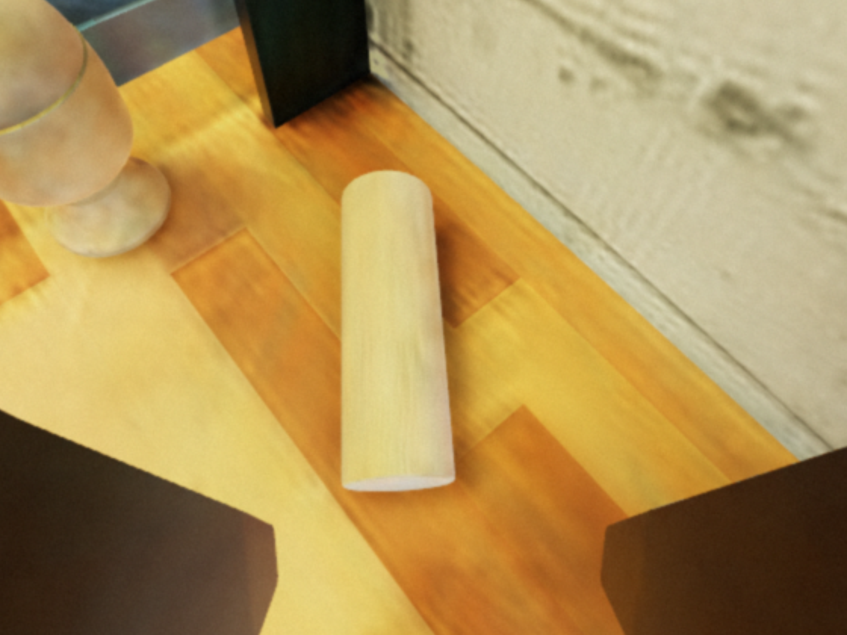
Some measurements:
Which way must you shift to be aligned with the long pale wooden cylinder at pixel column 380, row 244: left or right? The side of the gripper that the long pale wooden cylinder is on is the left.
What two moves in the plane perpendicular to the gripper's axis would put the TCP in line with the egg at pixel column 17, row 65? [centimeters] The planar move that aligns the end effector with the egg at pixel column 17, row 65 is 9.5 centimeters to the left and 8.8 centimeters up.
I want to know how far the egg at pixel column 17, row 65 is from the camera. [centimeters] Relative to the camera, the egg at pixel column 17, row 65 sits at a depth of 11.8 centimeters.
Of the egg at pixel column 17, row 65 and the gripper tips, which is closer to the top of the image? The egg at pixel column 17, row 65 is closer to the top edge than the gripper tips.
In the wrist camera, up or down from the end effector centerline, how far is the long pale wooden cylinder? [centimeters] The gripper's vertical error to the long pale wooden cylinder, expressed in its own frame, is 4.6 centimeters up.
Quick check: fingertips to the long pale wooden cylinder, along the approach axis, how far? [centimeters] Along the gripper's pointing direction, the long pale wooden cylinder lies ahead of the fingertips by 6.8 centimeters.
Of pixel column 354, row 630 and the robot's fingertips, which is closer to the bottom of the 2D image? Pixel column 354, row 630 is closer to the bottom edge than the robot's fingertips.
